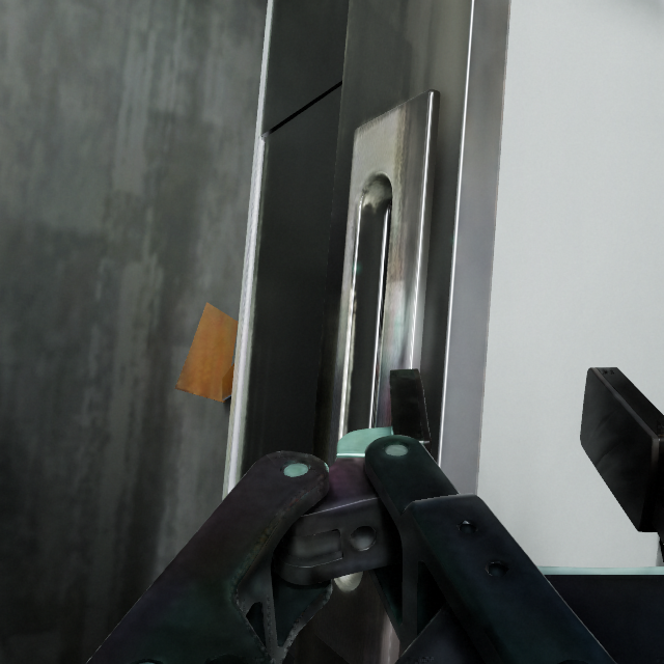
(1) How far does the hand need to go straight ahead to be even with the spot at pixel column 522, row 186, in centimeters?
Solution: The spot at pixel column 522, row 186 is 19cm ahead.
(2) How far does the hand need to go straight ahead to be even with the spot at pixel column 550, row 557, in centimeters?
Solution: The spot at pixel column 550, row 557 is 13cm ahead.
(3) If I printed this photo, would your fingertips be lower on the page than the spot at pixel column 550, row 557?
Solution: No.
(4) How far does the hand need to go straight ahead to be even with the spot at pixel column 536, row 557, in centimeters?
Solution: The spot at pixel column 536, row 557 is 12cm ahead.
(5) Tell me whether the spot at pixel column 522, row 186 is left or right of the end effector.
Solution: The spot at pixel column 522, row 186? right.
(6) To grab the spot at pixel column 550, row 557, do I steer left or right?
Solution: The answer is right.
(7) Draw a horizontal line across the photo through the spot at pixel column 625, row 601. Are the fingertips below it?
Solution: No.
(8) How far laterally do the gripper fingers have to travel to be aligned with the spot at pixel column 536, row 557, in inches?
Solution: It comes to 2in to the right.
